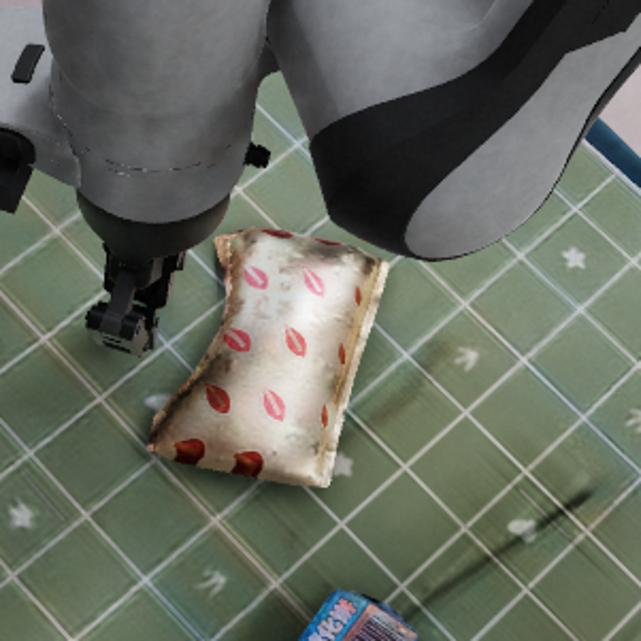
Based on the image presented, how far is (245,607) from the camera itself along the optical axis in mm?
762

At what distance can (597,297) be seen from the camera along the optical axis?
86.7cm

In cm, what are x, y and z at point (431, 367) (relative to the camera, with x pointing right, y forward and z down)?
(6.5, 83.4, 2.8)

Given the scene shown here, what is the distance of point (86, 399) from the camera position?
0.80m

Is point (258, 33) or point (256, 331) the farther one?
point (256, 331)

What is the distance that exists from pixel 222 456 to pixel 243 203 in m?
0.17

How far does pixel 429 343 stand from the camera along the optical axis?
0.84 m

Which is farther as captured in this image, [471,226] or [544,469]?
[544,469]

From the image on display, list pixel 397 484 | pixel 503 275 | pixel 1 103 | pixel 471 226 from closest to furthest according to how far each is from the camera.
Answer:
pixel 471 226
pixel 1 103
pixel 397 484
pixel 503 275

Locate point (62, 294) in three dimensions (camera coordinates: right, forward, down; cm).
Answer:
(-15.0, 82.7, -1.5)

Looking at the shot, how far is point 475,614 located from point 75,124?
0.36 metres

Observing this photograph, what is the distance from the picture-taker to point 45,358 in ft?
2.65

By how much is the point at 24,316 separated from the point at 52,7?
318 mm

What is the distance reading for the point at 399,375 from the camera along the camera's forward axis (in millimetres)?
830

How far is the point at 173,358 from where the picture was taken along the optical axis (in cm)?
81.8

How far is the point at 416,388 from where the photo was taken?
82.8 centimetres

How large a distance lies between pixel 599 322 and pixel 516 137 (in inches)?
14.68

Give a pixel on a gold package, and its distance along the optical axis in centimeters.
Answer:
(263, 360), 79.5 centimeters
